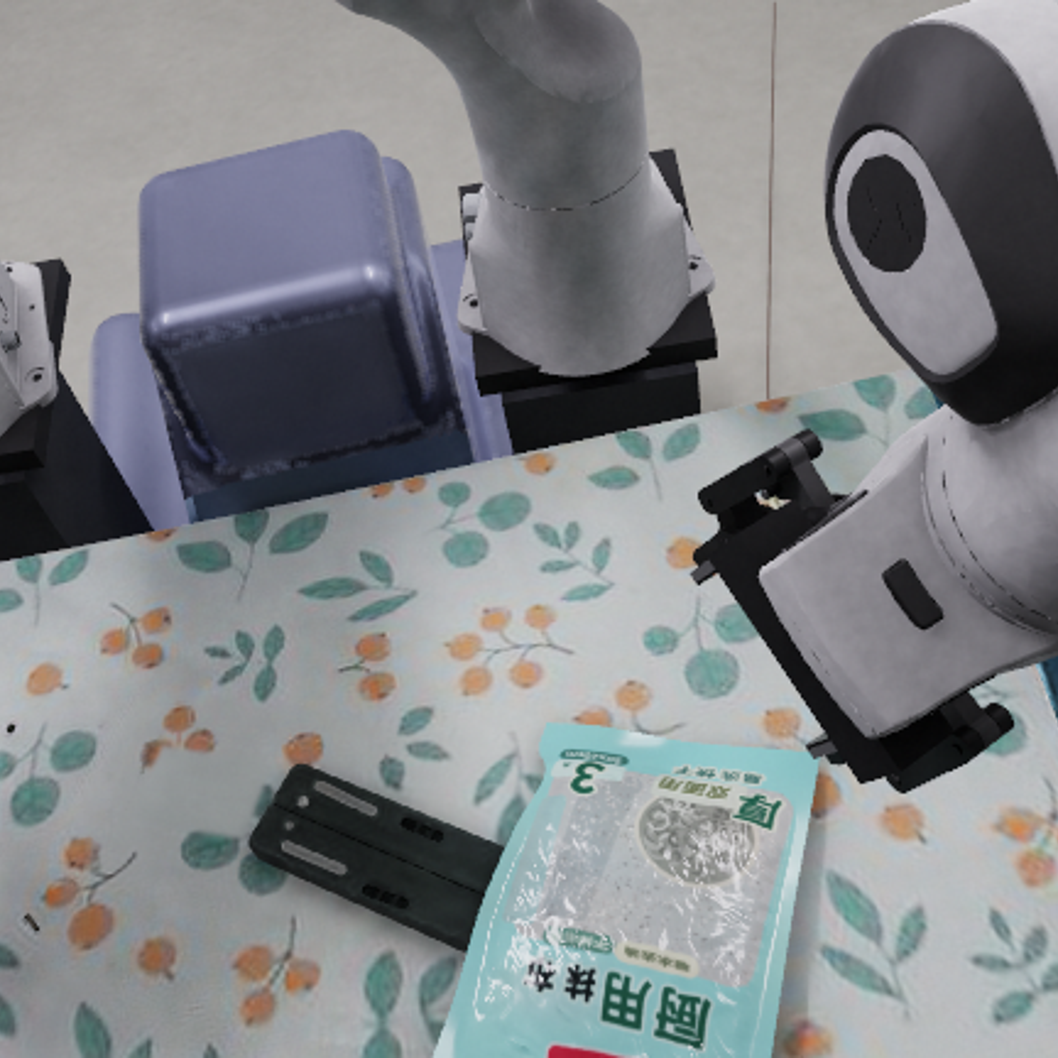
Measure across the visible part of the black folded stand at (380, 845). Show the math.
Physical size ~ 6.3 cm
Opposite edges: (354, 903), (399, 803)
Apparent size = sqrt((399 - 354)**2 + (903 - 803)**2) = 110 px
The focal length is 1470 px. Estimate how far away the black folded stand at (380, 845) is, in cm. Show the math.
Depth = focal length * physical size / apparent size = 1470 * 6.3 / 110 = 84.2 cm
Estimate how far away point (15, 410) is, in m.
1.09
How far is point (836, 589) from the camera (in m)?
0.45
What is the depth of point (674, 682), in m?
0.89
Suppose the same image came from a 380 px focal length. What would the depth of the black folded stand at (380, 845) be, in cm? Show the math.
Depth = focal length * physical size / apparent size = 380 * 6.3 / 110 = 21.8 cm
